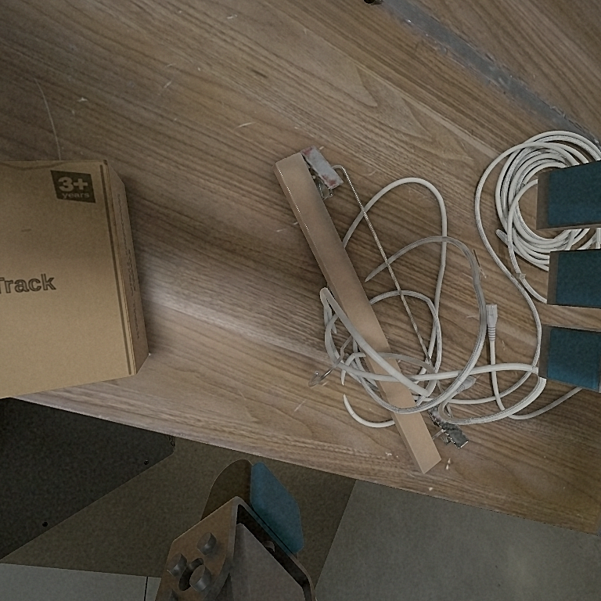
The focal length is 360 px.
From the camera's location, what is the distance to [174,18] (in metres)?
0.295

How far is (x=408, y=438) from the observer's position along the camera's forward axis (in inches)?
14.81

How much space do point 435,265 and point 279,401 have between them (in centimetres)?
22.3

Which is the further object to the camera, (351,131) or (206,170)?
(351,131)

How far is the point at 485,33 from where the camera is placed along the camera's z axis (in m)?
0.389

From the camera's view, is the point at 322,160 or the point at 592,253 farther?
the point at 322,160

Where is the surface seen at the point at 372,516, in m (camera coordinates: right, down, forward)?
(0.252, 0.761, 1.255)

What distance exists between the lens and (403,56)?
1.184ft

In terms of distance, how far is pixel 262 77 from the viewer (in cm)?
32.0

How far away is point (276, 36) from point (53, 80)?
0.187 meters

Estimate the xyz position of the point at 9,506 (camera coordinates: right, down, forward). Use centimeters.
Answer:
(-58.4, 41.4, 71.7)

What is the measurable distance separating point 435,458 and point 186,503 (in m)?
1.102

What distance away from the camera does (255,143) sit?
0.323 m

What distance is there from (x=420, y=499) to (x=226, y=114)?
1.188 metres

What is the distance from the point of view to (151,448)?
2.597 feet

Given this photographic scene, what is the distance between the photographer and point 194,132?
30.7cm

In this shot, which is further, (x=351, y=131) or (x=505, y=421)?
(x=505, y=421)
